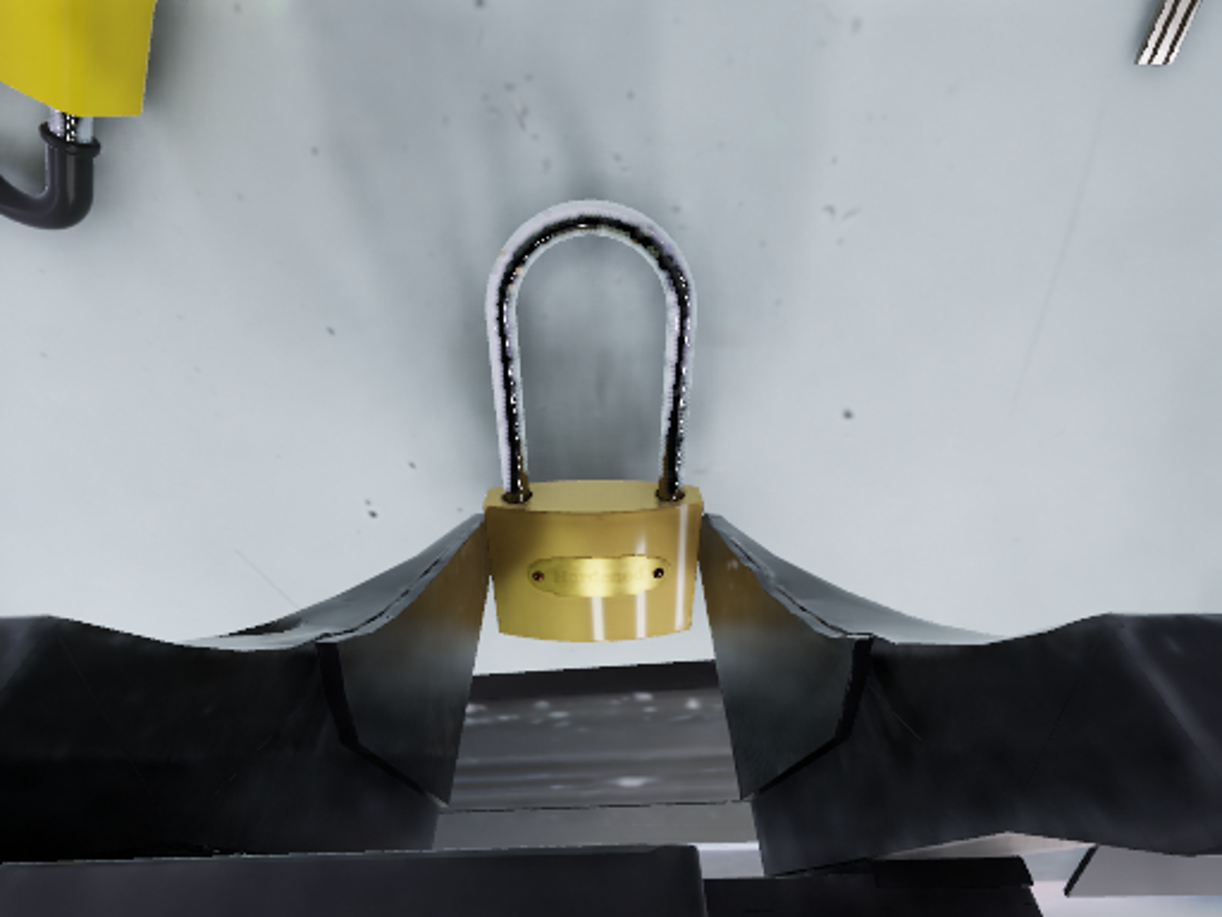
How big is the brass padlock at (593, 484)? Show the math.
True span ≈ 11.2 cm
Endpoints: (593, 200), (593, 642)
Span in pixels = 642 - 200 = 442 px
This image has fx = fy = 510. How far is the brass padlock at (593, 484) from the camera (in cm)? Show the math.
Depth = focal length × true span / span in pixels = 510 × 11.2 / 442 = 12.9 cm
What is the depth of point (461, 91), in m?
0.12
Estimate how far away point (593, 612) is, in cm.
14.3
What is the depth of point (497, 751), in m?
0.23
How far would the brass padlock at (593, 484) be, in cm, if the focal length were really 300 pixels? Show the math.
Depth = focal length × true span / span in pixels = 300 × 11.2 / 442 = 7.6 cm
